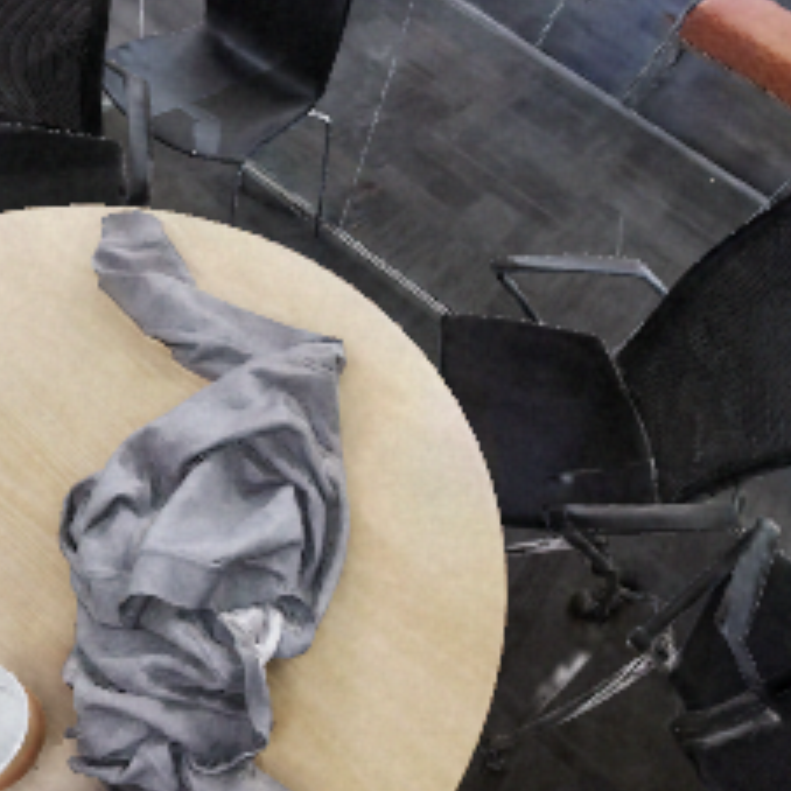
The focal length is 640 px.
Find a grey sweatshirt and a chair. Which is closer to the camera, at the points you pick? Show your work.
Grey sweatshirt: pixel (208, 498), depth ≈ 66.6 cm
Chair: pixel (554, 442), depth ≈ 121.2 cm
Compare the depths: 66.6 < 121.2
Closer to the camera: grey sweatshirt
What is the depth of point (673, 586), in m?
1.708
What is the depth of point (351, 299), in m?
0.931
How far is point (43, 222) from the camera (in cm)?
87.8
